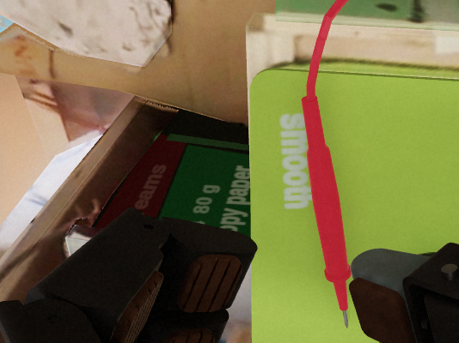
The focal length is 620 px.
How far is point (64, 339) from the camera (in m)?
0.11
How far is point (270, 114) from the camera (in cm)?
23.6
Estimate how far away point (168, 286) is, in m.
0.16
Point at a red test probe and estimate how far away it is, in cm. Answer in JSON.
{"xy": [327, 214], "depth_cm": 24.7}
